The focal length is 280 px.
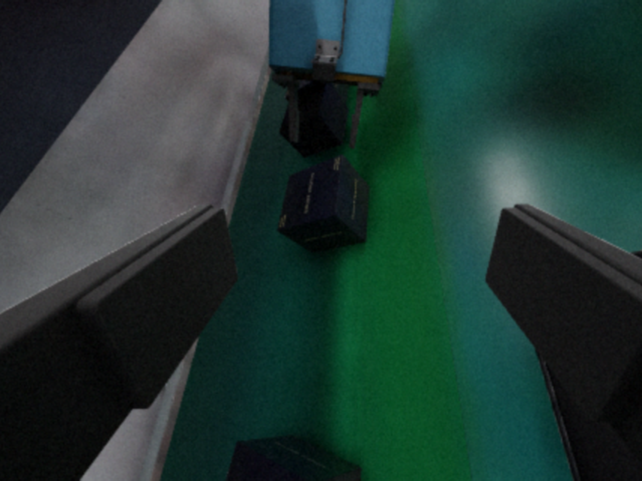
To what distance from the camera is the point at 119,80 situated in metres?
0.528

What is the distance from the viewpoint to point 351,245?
376mm

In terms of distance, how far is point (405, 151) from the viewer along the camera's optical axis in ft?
1.280

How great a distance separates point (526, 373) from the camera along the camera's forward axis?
0.681 feet

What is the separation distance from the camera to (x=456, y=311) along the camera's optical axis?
0.849ft

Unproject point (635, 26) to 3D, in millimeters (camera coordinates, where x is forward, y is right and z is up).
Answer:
(267, 333, 226)

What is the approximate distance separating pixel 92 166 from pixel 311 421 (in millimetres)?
486

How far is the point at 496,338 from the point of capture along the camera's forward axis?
0.753 feet

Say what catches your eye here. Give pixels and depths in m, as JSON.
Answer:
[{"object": "dark navy box", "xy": [313, 221], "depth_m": 0.332}]

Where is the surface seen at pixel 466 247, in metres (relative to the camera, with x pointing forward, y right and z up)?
(0.279, 0.154, -0.007)

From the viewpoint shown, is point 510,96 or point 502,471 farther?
point 510,96

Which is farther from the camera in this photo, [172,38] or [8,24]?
[172,38]

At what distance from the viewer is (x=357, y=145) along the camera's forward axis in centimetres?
46.2

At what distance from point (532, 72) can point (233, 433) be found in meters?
0.577

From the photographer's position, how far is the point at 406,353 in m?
0.271

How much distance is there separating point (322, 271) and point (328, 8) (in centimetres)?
31.2

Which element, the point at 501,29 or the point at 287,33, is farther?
the point at 501,29

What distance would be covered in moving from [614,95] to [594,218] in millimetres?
139
